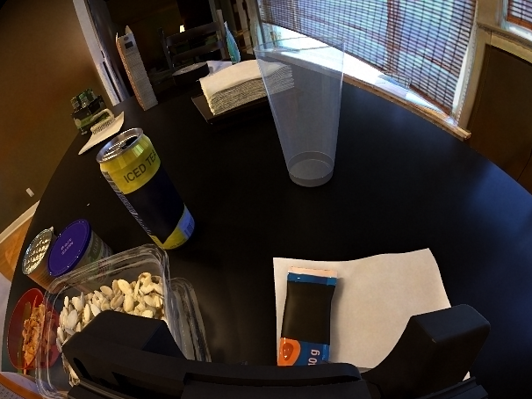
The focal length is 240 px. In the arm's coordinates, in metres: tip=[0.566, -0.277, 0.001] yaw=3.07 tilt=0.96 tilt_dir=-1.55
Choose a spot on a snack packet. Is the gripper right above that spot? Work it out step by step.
Snack packet: at (309, 303)
Spot straight below the gripper: (289, 369)
Error right in the image ≈ 0.018 m
Error up in the image ≈ 0.055 m
Image right, in the arm's axes = (cos(yaw), sin(yaw)) = (cos(3.07), sin(3.07)) = (-0.997, 0.072)
Image up, in the arm's axes = (-sin(yaw), cos(yaw)) = (-0.072, -0.997)
Move = error right · image right + error up · image up = 0.018 · (-0.997, 0.072) + 0.055 · (-0.072, -0.997) = (-0.022, -0.054) m
New position = tip + move = (0.566, -0.277) + (-0.022, -0.054) = (0.544, -0.331) m
Length of the move = √((-0.022)² + (-0.054)²) = 0.058 m
Lined up (within 0.02 m)? 0.058 ≥ 0.02, so no
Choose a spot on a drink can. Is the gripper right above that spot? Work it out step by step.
Drink can: at (126, 162)
Spot straight below the gripper: (289, 369)
Error right in the image ≈ -0.122 m
Error up in the image ≈ 0.132 m
Image right, in the arm's axes = (cos(yaw), sin(yaw)) = (cos(3.07), sin(3.07)) = (-0.997, 0.072)
Image up, in the arm's axes = (-sin(yaw), cos(yaw)) = (-0.072, -0.997)
Move = error right · image right + error up · image up = -0.122 · (-0.997, 0.072) + 0.132 · (-0.072, -0.997) = (0.112, -0.140) m
New position = tip + move = (0.566, -0.277) + (0.112, -0.140) = (0.678, -0.417) m
Length of the move = √(0.112² + (-0.140)²) = 0.179 m
Lined up (within 0.02 m)? 0.179 ≥ 0.02, so no
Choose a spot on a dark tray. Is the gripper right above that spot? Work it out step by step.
Dark tray: at (232, 119)
Spot straight below the gripper: (289, 369)
Error right in the image ≈ -0.104 m
Error up in the image ≈ 0.431 m
Image right, in the arm's axes = (cos(yaw), sin(yaw)) = (cos(3.07), sin(3.07)) = (-0.997, 0.072)
Image up, in the arm's axes = (-sin(yaw), cos(yaw)) = (-0.072, -0.997)
Move = error right · image right + error up · image up = -0.104 · (-0.997, 0.072) + 0.431 · (-0.072, -0.997) = (0.073, -0.437) m
New position = tip + move = (0.566, -0.277) + (0.073, -0.437) = (0.639, -0.714) m
Length of the move = √(0.073² + (-0.437)²) = 0.443 m
Lined up (within 0.02 m)? 0.443 ≥ 0.02, so no
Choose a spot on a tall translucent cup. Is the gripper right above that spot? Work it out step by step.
Tall translucent cup: at (315, 114)
Spot straight below the gripper: (289, 369)
Error right in the image ≈ 0.042 m
Error up in the image ≈ 0.207 m
Image right, in the arm's axes = (cos(yaw), sin(yaw)) = (cos(3.07), sin(3.07)) = (-0.997, 0.072)
Image up, in the arm's axes = (-sin(yaw), cos(yaw)) = (-0.072, -0.997)
Move = error right · image right + error up · image up = 0.042 · (-0.997, 0.072) + 0.207 · (-0.072, -0.997) = (-0.057, -0.203) m
New position = tip + move = (0.566, -0.277) + (-0.057, -0.203) = (0.509, -0.480) m
Length of the move = √((-0.057)² + (-0.203)²) = 0.211 m
Lined up (within 0.02 m)? 0.211 ≥ 0.02, so no
